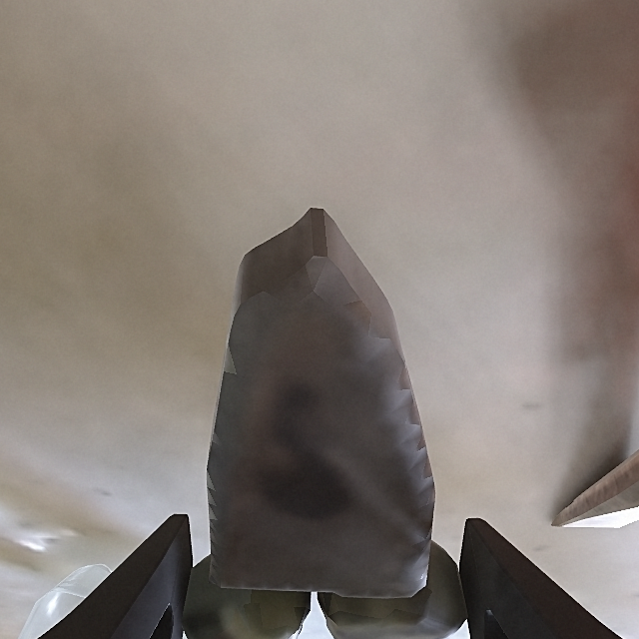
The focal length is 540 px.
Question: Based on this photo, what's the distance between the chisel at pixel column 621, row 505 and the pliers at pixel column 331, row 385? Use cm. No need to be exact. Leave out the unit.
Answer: 16

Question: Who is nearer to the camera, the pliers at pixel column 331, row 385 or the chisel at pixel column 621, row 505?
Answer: pliers

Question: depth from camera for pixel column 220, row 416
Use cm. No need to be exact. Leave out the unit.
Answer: 6

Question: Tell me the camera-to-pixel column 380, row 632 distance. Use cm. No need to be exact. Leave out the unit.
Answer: 10

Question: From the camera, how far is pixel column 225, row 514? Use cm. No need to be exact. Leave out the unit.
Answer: 8

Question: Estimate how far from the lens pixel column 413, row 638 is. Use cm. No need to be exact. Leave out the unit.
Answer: 10

